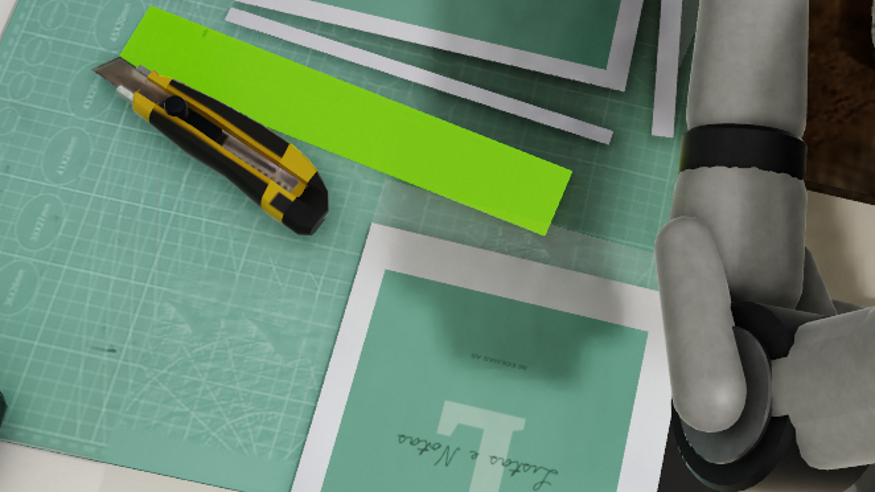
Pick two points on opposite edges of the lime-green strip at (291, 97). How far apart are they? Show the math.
Real size ≈ 30.0 cm
Edges: (131, 35), (559, 203)
Apparent size = √((559 − 131)² + (203 − 35)²) = 460 px
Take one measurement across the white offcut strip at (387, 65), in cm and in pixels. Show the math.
Real size ≈ 26.8 cm
Edges: (227, 13), (610, 138)
Apparent size = √((610 − 227)² + (138 − 13)²) = 403 px
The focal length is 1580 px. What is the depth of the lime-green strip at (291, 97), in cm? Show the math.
Depth = focal length × real size / apparent size = 1580 × 30.0 / 460 = 103.0 cm
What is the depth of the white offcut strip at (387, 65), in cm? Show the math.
Depth = focal length × real size / apparent size = 1580 × 26.8 / 403 = 105.1 cm
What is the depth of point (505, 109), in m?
1.057
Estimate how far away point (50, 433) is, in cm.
91.4
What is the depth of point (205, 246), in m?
0.981
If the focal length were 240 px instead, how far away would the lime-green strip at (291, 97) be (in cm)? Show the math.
Depth = focal length × real size / apparent size = 240 × 30.0 / 460 = 15.7 cm
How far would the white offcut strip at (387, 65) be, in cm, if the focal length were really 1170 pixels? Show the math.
Depth = focal length × real size / apparent size = 1170 × 26.8 / 403 = 77.8 cm
